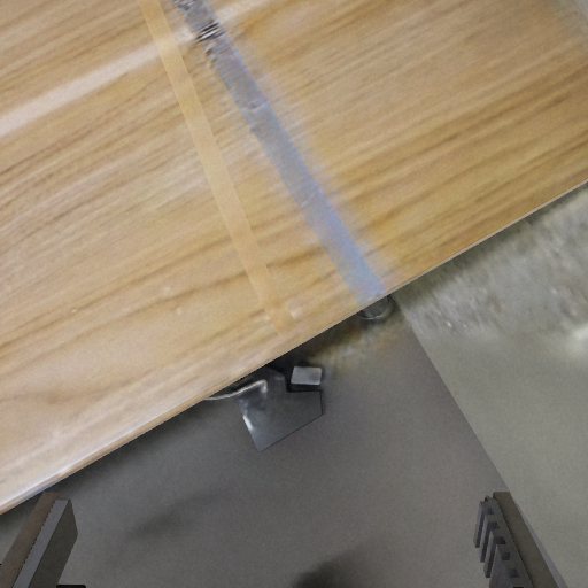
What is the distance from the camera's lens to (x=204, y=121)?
39.3 cm

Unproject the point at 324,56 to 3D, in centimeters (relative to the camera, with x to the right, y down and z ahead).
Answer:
(2.1, -16.0, 40.1)

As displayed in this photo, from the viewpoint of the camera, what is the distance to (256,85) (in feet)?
1.303

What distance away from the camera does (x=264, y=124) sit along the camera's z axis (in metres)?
0.392

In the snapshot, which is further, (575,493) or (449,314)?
(449,314)

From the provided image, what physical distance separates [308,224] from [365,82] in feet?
0.349

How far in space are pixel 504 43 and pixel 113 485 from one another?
3.577 ft

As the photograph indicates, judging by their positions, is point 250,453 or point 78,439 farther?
point 250,453

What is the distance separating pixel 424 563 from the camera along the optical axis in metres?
1.168

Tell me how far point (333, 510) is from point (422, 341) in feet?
1.254

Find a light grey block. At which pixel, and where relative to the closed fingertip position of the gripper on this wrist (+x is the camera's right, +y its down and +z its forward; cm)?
[308, 376], offset (3.3, 11.6, 107.0)

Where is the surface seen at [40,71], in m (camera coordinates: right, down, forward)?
(-0.170, -0.149, 0.399)

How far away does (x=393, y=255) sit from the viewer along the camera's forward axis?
1.237 ft

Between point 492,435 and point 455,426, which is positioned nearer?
point 492,435

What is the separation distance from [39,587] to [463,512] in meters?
1.197

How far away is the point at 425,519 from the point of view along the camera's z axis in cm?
118.2

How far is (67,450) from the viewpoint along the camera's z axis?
35.6 cm

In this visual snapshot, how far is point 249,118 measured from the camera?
393 millimetres
